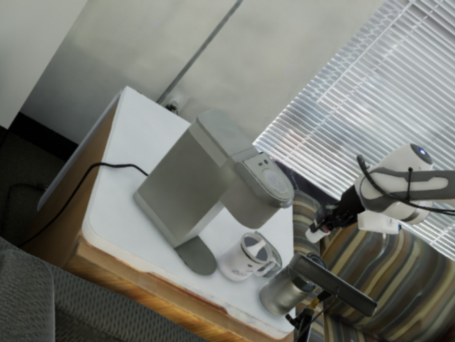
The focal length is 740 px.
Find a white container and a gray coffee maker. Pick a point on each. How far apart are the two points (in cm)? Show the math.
White container: pixel (235, 264), depth ≈ 179.8 cm
Gray coffee maker: pixel (182, 202), depth ≈ 172.4 cm
Gap across the image ≈ 19.6 cm
Depth gap = 179.8 − 172.4 = 7.4 cm
Total distance = √(gap across the image² + depth gap²) = √(19.6² + 7.4²) = 21.0 cm
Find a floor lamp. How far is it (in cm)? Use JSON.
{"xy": [203, 47], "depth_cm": 213.4}
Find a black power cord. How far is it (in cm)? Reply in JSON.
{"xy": [21, 245], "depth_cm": 220.5}
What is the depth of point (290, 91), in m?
2.542
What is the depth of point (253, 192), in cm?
161.4
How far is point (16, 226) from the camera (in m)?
2.462
